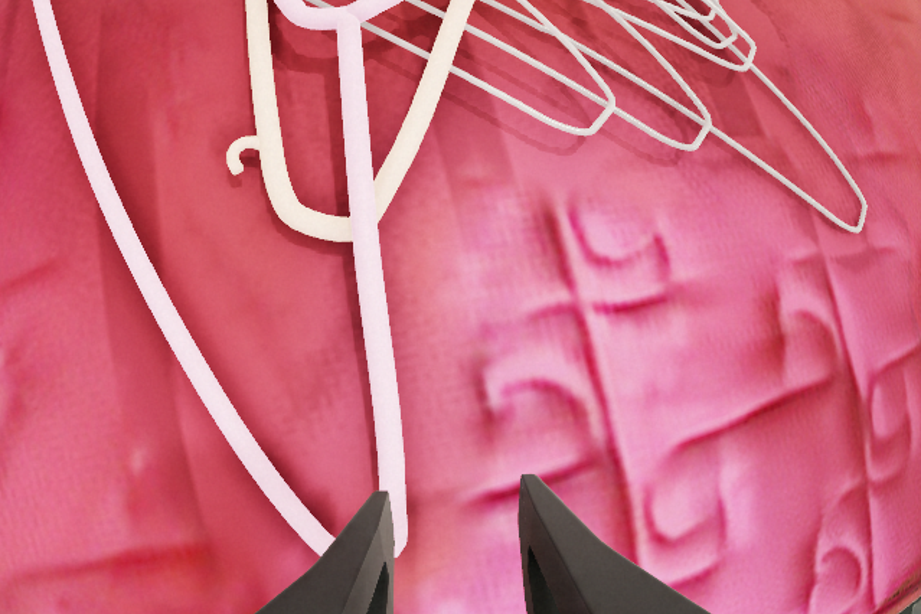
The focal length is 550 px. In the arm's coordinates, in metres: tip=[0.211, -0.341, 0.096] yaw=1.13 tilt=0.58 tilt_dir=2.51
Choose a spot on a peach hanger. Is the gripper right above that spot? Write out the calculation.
Peach hanger: at (276, 170)
Where the gripper would land: (423, 458)
Error right in the image ≈ -0.050 m
Error up in the image ≈ 0.102 m
Image right, in the arm's axes = (cos(yaw), sin(yaw)) = (cos(1.13), sin(1.13)) = (0.427, 0.904)
Image up, in the arm's axes = (-sin(yaw), cos(yaw)) = (-0.904, 0.427)
Move = error right * image right + error up * image up = -0.050 * (0.427, 0.904) + 0.102 * (-0.904, 0.427) = (-0.114, -0.002) m
Goal = tip + move = (0.211, -0.341) + (-0.114, -0.002) = (0.097, -0.343) m
Length of the move = sqrt((-0.114)^2 + (-0.002)^2) = 0.114 m
Lined up (within 0.02 m)? 0.114 >= 0.02, so no
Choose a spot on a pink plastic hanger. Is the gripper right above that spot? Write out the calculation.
Pink plastic hanger: at (113, 214)
Where the gripper would land: (423, 458)
Error right in the image ≈ -0.115 m
Error up in the image ≈ 0.092 m
Image right, in the arm's axes = (cos(yaw), sin(yaw)) = (cos(1.13), sin(1.13)) = (0.427, 0.904)
Image up, in the arm's axes = (-sin(yaw), cos(yaw)) = (-0.904, 0.427)
Move = error right * image right + error up * image up = -0.115 * (0.427, 0.904) + 0.092 * (-0.904, 0.427) = (-0.132, -0.065) m
Goal = tip + move = (0.211, -0.341) + (-0.132, -0.065) = (0.079, -0.406) m
Length of the move = sqrt((-0.132)^2 + (-0.065)^2) = 0.147 m
Lined up (within 0.02 m)? 0.147 >= 0.02, so no
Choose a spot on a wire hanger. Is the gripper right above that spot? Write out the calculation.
Wire hanger: at (598, 124)
Where the gripper would land: (423, 458)
Error right in the image ≈ 0.071 m
Error up in the image ≈ 0.126 m
Image right, in the arm's axes = (cos(yaw), sin(yaw)) = (cos(1.13), sin(1.13)) = (0.427, 0.904)
Image up, in the arm's axes = (-sin(yaw), cos(yaw)) = (-0.904, 0.427)
Move = error right * image right + error up * image up = 0.071 * (0.427, 0.904) + 0.126 * (-0.904, 0.427) = (-0.084, 0.118) m
Goal = tip + move = (0.211, -0.341) + (-0.084, 0.118) = (0.127, -0.223) m
Length of the move = sqrt((-0.084)^2 + 0.118^2) = 0.145 m
Lined up (within 0.02 m)? 0.145 >= 0.02, so no
